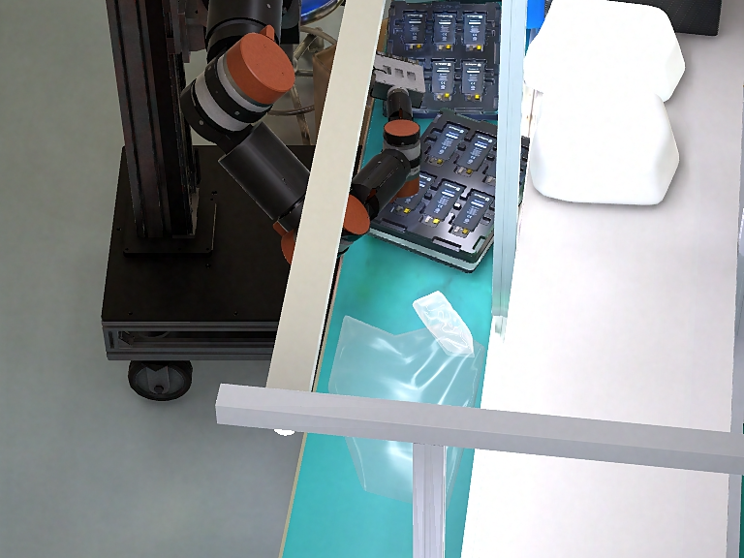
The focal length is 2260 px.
- How much distance lies between the small clear bag at <449, 320> and the black battery tray at <387, 220>, point to point? [centimetres] A rough figure will do.
- About 27 cm.
- Is the white rounded block at <574, 138> small enough across to fit a 56 cm opening?
- Yes.
- Which has the larger depth value, the white rounded block at <574, 138> or the battery at <415, 32>?
- The battery.
- Judging from the image, how far is the battery at <415, 32> from the white rounded block at <574, 138>? [centimetres] A rough figure will do.
- About 77 cm.
- The small clear bag at <449, 320> — how wide is it in reality? [centimetres] A rough figure will do.
- About 6 cm.
